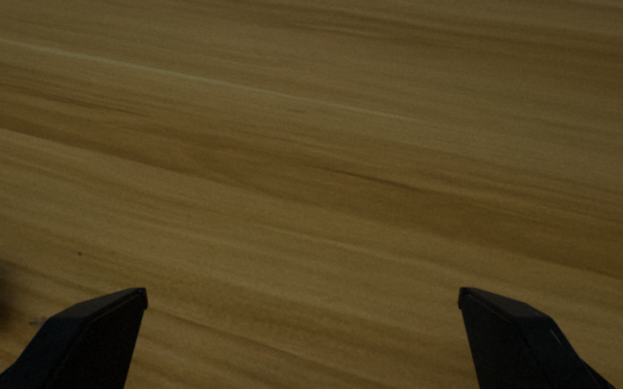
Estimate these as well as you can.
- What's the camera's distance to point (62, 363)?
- Roughly 0.087 m.
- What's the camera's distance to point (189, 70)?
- Roughly 0.360 m.
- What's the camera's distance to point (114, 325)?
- Roughly 0.108 m.
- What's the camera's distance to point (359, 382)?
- Roughly 0.199 m.
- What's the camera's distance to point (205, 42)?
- Roughly 0.388 m.
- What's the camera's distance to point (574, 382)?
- Roughly 0.082 m.
